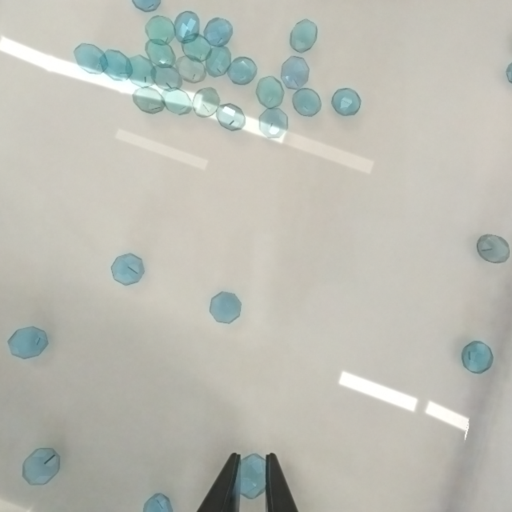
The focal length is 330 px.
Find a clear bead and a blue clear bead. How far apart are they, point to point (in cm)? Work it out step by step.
Clear bead: pixel (492, 248), depth: about 11.1 cm
Blue clear bead: pixel (46, 460), depth: about 10.5 cm
Gap in the image plane: about 16.2 cm
Depth gap = 11.1 - 10.5 = 0.6 cm
Straight-line distance = sqrt(gap in the image plane^2 + depth gap^2) = sqrt(16.2^2 + 0.6^2) = 16.2 cm
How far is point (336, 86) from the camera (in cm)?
12.5
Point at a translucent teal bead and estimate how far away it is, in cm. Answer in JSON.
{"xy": [223, 58], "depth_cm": 11.6}
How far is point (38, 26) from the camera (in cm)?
12.7
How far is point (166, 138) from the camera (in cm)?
12.3
